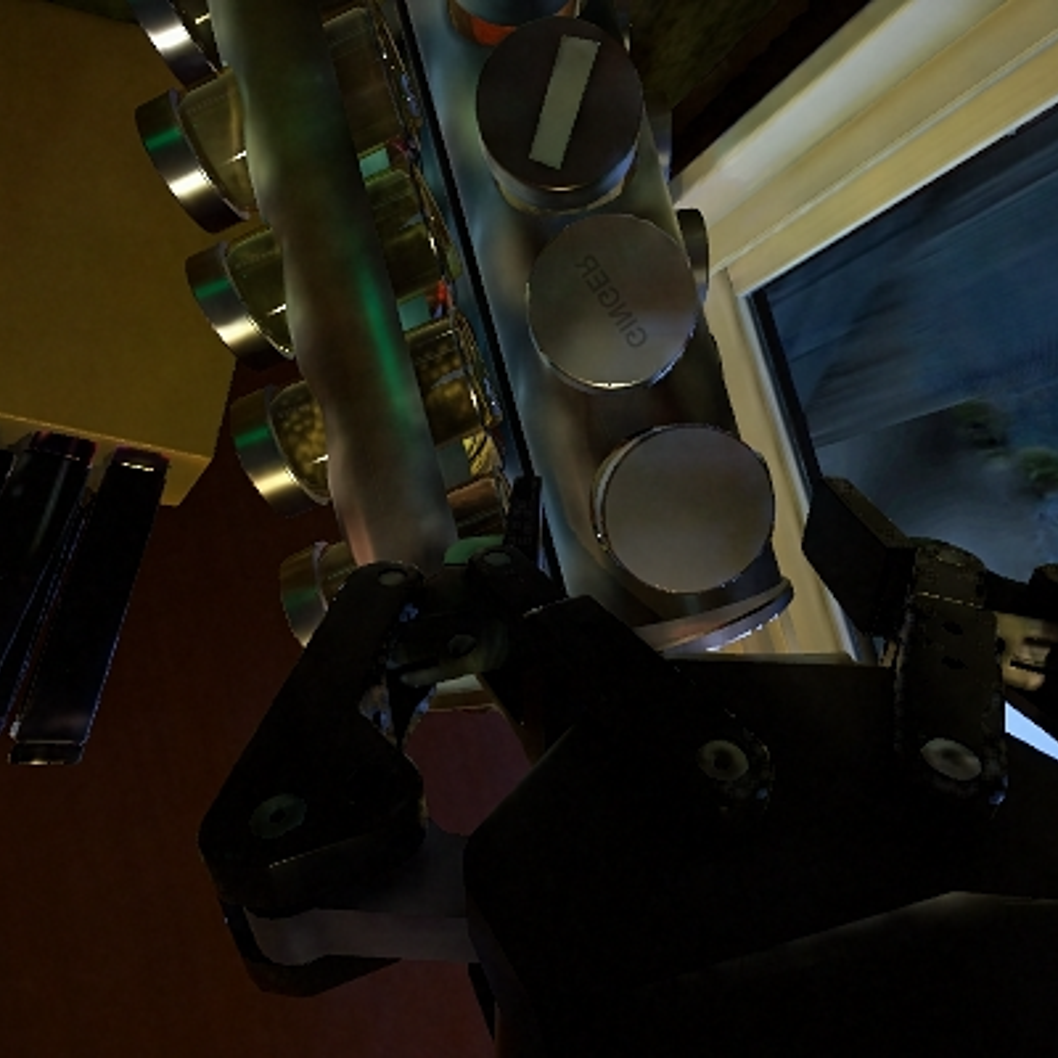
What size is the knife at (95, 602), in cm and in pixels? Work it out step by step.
Physical size ≈ 12.4 cm
Edges: (42, 764), (147, 449)
Size in pixels = sqrt((147 - 42)^2 + (764 - 449)^2) = 332 px
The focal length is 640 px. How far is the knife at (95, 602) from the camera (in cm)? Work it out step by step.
Distance = focal length * physical size / size in pixels = 640 * 12.4 / 332 = 23.9 cm
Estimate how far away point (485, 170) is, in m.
0.205
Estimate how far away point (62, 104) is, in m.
0.274
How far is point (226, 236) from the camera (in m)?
0.301
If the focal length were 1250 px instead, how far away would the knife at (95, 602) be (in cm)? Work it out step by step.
Distance = focal length * physical size / size in pixels = 1250 * 12.4 / 332 = 46.7 cm
